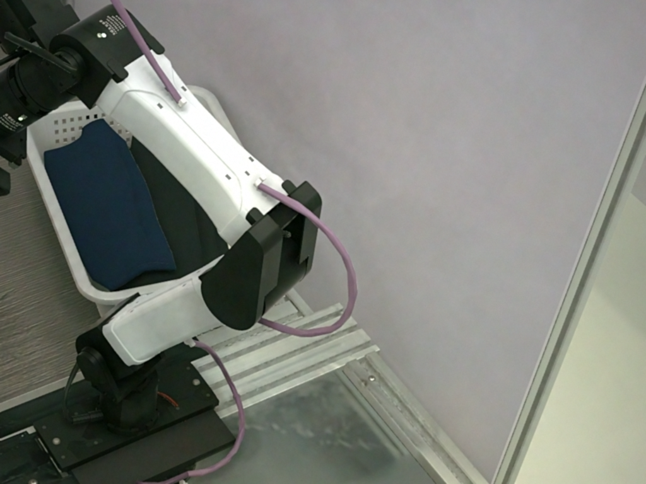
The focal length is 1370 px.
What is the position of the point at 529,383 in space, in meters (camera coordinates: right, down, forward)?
(0.218, 0.150, 1.442)

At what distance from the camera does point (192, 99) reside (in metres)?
1.217

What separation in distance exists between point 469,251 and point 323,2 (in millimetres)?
330

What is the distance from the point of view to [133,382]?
1.467 meters

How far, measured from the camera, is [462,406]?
5.123 feet

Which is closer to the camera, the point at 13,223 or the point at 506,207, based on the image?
the point at 506,207

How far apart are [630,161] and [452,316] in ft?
1.093

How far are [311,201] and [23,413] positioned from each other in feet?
1.688

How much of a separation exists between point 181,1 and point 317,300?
0.439m

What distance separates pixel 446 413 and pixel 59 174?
0.572 meters

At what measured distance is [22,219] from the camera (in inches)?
68.87

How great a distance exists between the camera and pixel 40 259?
1.703m

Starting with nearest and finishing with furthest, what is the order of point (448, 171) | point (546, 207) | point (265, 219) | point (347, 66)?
point (265, 219) → point (546, 207) → point (448, 171) → point (347, 66)

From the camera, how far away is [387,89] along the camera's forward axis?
4.877 ft

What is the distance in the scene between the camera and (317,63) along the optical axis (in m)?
1.588

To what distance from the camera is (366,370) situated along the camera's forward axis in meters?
1.642

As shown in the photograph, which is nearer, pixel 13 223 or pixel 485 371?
pixel 485 371

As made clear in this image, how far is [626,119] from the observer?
1196 mm

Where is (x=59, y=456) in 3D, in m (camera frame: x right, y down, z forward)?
(-0.284, 0.231, 1.471)

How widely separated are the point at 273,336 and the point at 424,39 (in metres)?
0.450

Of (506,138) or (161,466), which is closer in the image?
(506,138)

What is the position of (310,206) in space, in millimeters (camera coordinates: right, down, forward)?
(-12, -32, 1220)

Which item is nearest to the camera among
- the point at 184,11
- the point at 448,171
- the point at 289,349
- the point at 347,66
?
the point at 448,171
